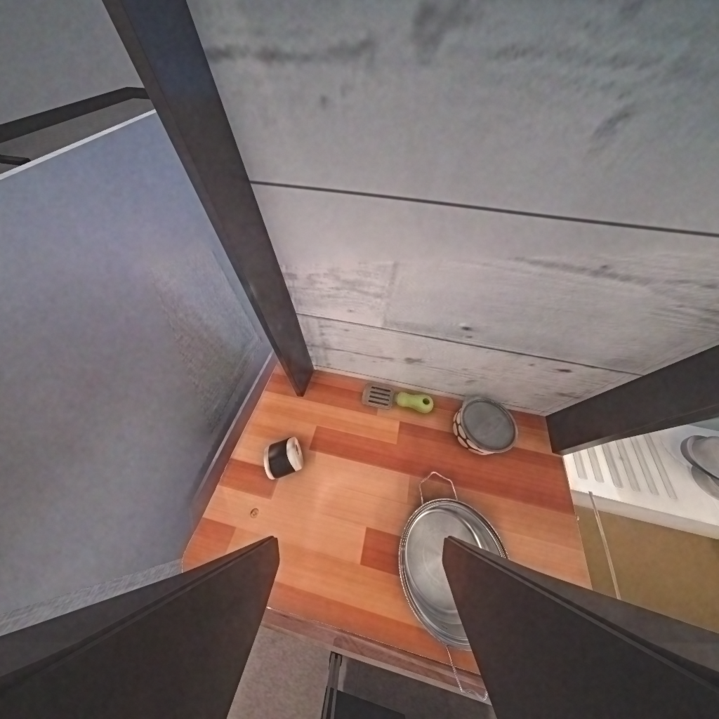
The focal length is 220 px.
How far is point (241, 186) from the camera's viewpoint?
0.417 ft

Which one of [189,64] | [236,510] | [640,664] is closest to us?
[640,664]

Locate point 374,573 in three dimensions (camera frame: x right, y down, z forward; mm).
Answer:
(15, 206, 215)

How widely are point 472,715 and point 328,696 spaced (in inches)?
14.83

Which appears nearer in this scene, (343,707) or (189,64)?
(189,64)

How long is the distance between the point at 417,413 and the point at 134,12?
32.7 centimetres

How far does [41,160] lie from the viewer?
0.552ft

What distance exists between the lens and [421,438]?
280 mm

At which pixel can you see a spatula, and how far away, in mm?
[417, 404], 285 mm

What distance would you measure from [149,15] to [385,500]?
1.104ft

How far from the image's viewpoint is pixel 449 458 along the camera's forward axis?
0.881 ft

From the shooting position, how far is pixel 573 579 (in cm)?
21.4

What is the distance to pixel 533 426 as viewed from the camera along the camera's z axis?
0.946 feet

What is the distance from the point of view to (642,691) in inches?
0.97

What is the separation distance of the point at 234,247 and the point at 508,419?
31.6cm

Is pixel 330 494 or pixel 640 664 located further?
pixel 330 494

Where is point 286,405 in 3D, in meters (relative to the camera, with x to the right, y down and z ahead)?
(-0.099, 0.062, 0.301)

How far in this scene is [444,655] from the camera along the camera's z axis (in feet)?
0.62
